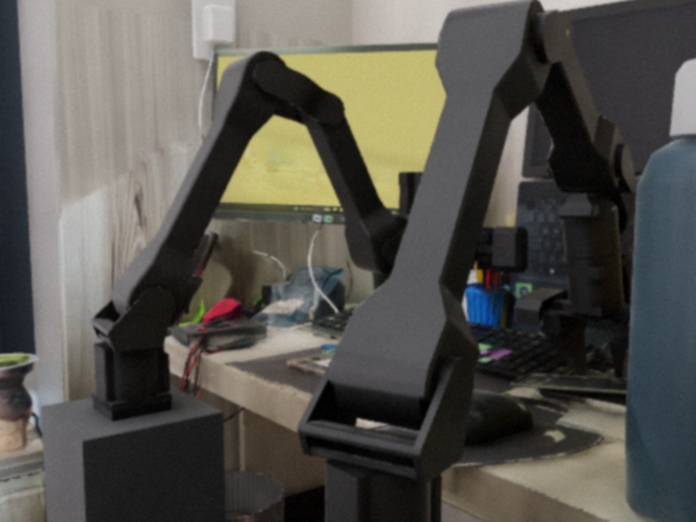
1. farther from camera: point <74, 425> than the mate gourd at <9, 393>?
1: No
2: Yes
1
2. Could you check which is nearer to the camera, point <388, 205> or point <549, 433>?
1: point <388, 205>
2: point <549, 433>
2
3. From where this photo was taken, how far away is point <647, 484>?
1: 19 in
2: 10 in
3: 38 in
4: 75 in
1
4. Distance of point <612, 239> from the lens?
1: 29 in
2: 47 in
1
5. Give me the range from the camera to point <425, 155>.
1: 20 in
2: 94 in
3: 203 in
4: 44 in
4
